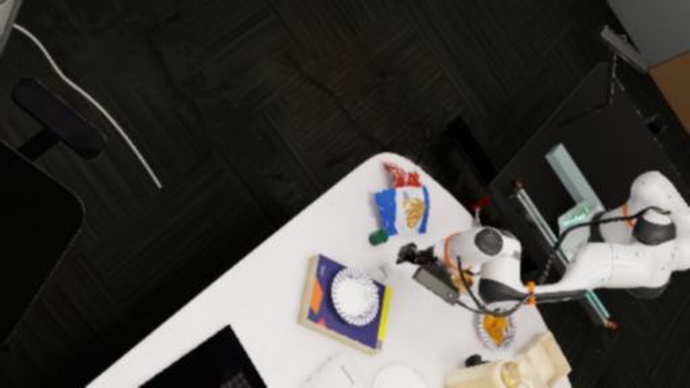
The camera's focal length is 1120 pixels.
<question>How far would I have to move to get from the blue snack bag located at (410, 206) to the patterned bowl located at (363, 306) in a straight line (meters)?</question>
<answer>0.36</answer>
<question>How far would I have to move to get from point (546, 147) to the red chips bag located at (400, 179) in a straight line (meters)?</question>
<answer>0.61</answer>
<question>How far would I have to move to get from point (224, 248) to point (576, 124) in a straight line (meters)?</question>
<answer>1.21</answer>
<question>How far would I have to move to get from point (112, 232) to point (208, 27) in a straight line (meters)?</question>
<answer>0.87</answer>
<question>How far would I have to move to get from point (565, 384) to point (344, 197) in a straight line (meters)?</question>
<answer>0.92</answer>
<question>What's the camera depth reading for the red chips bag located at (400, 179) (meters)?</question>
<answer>3.09</answer>
